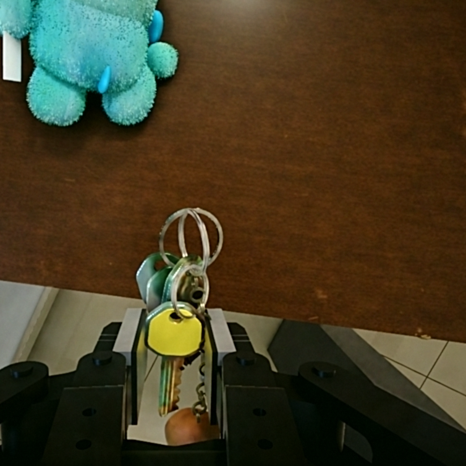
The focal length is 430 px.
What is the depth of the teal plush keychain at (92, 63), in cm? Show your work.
Real size ≈ 8.8 cm
Edge pixels: (3, 63), (178, 63)
Apparent size = 178 - 3 = 175 px
Distance = focal length · real size / apparent size = 430 · 8.8 / 175 = 21.6 cm
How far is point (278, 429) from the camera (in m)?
0.075
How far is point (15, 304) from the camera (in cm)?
72.7
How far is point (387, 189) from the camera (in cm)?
24.9
